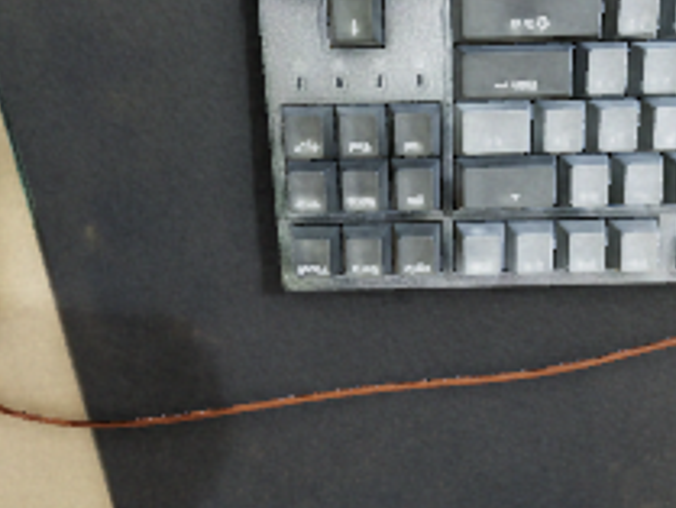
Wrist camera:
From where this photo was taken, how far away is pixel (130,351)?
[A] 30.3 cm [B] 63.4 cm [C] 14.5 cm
[A] 30.3 cm
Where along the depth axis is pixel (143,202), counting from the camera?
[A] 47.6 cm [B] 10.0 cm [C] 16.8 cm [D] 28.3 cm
[D] 28.3 cm
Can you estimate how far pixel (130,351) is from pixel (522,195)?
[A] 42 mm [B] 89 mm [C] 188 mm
[C] 188 mm
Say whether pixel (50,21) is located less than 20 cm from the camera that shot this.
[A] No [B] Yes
[A] No
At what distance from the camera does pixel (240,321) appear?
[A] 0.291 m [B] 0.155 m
[A] 0.291 m
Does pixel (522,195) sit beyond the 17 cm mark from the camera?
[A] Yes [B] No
[A] Yes
